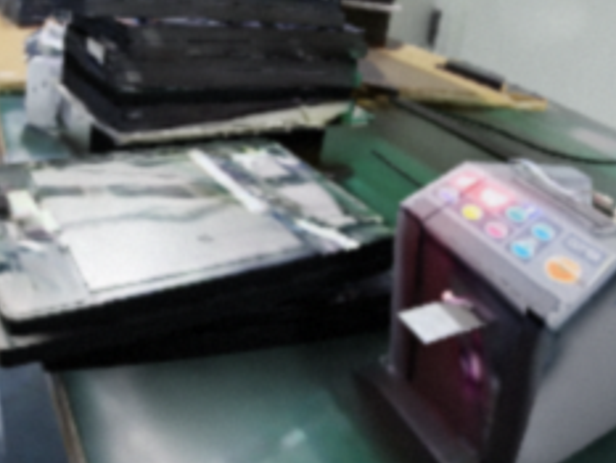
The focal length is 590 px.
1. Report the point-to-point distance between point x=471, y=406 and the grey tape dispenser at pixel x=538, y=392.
distance from point x=471, y=406 to the grey tape dispenser at pixel x=538, y=392 is roughly 68 mm
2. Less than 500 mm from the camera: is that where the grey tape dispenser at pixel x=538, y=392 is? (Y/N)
Y
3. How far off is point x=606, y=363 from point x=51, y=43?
The direct distance between point x=51, y=43 and point x=606, y=363 works out to 572 mm.
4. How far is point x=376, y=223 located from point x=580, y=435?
A straight line from point x=376, y=223 to point x=580, y=435 would be 182 mm long.
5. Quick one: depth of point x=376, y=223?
Point x=376, y=223 has a depth from the camera of 372 mm.
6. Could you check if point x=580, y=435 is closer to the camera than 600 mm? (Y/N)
Y
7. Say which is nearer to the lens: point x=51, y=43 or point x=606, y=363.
Between point x=51, y=43 and point x=606, y=363, the one that comes first in depth is point x=606, y=363.
